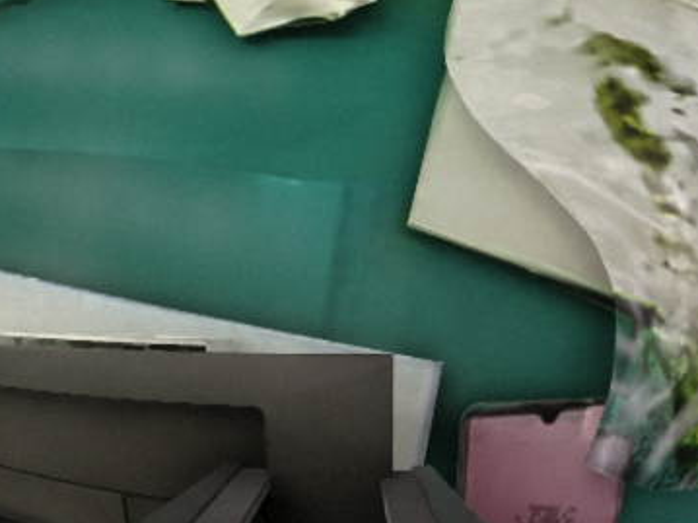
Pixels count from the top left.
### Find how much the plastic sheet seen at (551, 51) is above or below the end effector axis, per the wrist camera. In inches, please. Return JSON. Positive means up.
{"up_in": 5.8}

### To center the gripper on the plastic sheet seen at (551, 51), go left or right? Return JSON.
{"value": "right"}

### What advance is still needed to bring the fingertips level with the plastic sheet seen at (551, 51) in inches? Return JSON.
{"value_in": 1.2}

